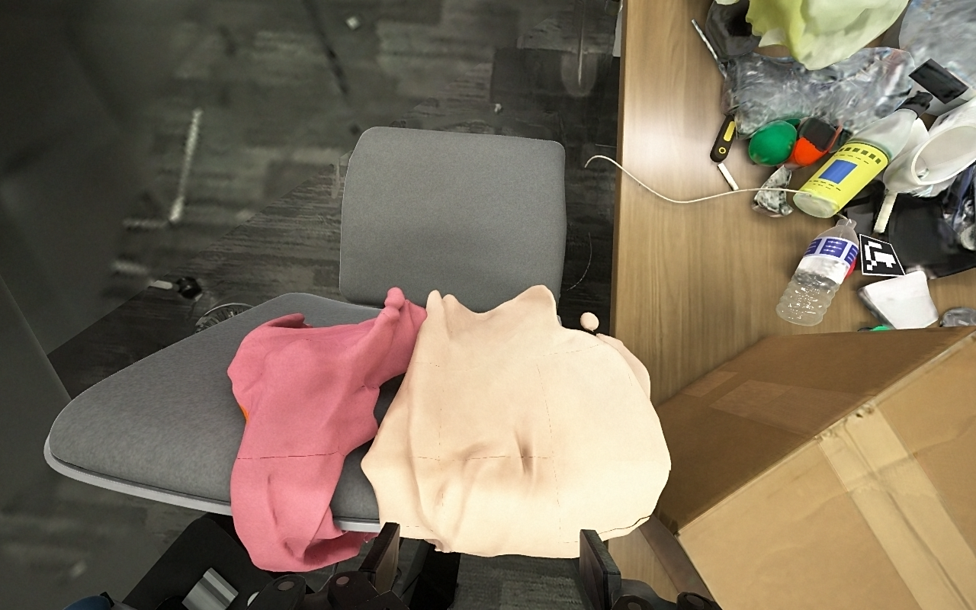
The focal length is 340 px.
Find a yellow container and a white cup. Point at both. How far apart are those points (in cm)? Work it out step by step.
Yellow container: at (830, 189), depth ≈ 53.6 cm
White cup: at (942, 155), depth ≈ 55.6 cm
Difference across the image ≈ 21.1 cm
Depth difference = 55.6 - 53.6 = 2.0 cm
Total distance = √(difference across the image² + depth difference²) = √(21.1² + 2.0²) = 21.2 cm
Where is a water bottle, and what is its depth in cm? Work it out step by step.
Pixel: (836, 258)
Edge pixels: (793, 323), (846, 225)
Span in pixels = √((846 - 793)² + (323 - 225)²) = 111 px
Real span ≈ 17.1 cm
Distance from the camera = focal length · real span / span in pixels = 340 · 17.1 / 111 = 52.4 cm
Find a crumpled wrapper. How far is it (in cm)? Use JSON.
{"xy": [768, 201], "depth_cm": 58.5}
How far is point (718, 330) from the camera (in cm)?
57.9
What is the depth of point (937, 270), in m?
0.565
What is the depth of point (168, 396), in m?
0.270
